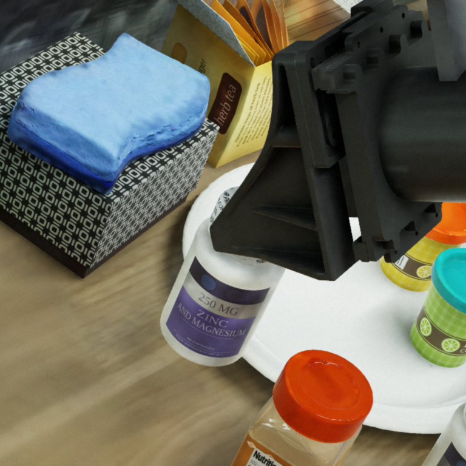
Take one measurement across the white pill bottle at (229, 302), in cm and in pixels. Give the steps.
Real size: about 4.5 cm
Opposite edges: (177, 277), (261, 318)
Apparent size = sqrt((261 - 177)^2 + (318 - 277)^2) = 93 px
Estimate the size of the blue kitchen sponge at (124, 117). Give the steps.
Real size: about 8.1 cm
Opposite edges: (45, 73), (174, 146)
Apparent size = sqrt((174 - 45)^2 + (146 - 73)^2) = 148 px
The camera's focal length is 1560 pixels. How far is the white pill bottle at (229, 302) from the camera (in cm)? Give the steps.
Distance from the camera = focal length * real size / apparent size = 1560 * 4.5 / 93 = 75.5 cm
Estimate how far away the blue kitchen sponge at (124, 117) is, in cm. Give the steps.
Distance from the camera = focal length * real size / apparent size = 1560 * 8.1 / 148 = 85.4 cm
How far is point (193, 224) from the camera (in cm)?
89.0
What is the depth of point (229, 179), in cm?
93.0
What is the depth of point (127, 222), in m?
0.856
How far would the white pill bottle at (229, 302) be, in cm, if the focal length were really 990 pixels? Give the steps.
Distance from the camera = focal length * real size / apparent size = 990 * 4.5 / 93 = 47.9 cm
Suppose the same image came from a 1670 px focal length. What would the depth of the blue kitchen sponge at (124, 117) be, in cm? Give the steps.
Distance from the camera = focal length * real size / apparent size = 1670 * 8.1 / 148 = 91.4 cm
